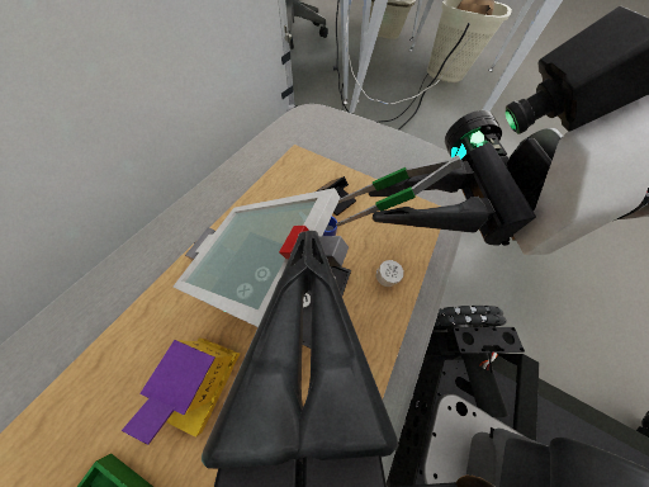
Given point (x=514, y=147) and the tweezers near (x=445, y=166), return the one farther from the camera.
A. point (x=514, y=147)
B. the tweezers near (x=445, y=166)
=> A
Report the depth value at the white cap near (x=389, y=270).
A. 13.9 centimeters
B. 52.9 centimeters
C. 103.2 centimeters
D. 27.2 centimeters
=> D
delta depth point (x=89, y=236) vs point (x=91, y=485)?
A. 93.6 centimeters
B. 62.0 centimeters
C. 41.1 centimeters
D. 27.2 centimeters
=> D
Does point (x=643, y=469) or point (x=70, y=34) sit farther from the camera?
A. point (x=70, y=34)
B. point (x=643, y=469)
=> A
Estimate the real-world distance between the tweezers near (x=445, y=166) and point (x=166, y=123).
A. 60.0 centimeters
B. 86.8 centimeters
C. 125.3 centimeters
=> A
